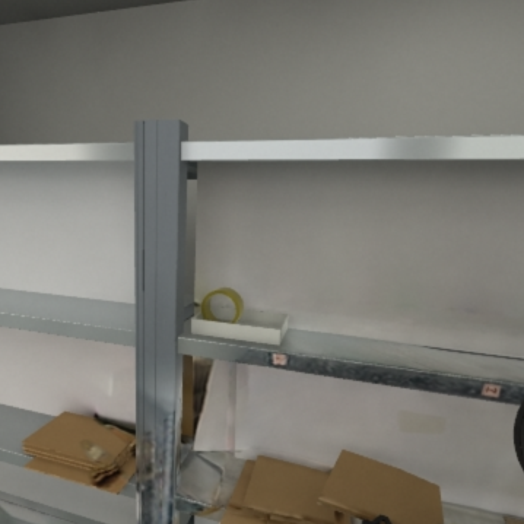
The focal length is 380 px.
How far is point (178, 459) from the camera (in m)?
0.919
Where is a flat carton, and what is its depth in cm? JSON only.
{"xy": [424, 515], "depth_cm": 72.0}
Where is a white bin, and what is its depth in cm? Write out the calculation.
Location: (267, 334)
Endpoints: (191, 319), (285, 330)
Size in pixels = √((285 - 191)² + (330 - 319)²) = 95 px
True size ≈ 20.8 cm
Distance from the camera = focal length × true size / size in pixels = 380 × 20.8 / 95 = 83.2 cm
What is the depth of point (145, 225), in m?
0.782
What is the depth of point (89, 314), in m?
0.975
